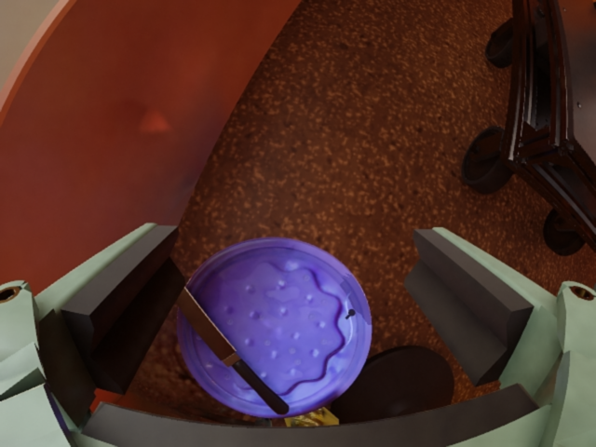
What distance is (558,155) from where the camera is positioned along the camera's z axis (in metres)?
0.239

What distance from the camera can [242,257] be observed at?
30.6 centimetres

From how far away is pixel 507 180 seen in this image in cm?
43.5

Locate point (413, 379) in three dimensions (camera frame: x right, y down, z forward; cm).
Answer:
(24.3, 32.7, 49.8)

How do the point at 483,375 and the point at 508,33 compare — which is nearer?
the point at 483,375

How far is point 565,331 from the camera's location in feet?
0.088

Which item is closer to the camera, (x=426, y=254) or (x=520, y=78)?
(x=426, y=254)

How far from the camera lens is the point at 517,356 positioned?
44 mm

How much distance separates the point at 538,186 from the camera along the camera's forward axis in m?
0.322

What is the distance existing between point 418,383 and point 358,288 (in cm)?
37.3

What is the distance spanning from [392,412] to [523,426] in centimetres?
60.2

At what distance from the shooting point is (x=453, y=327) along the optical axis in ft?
0.206

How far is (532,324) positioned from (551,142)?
0.335 meters

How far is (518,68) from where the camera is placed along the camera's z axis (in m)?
0.323

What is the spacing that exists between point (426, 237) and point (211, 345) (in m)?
0.280

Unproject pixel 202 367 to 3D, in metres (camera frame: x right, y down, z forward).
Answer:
(-0.113, 0.171, 0.294)

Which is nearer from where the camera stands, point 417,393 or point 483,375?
point 483,375
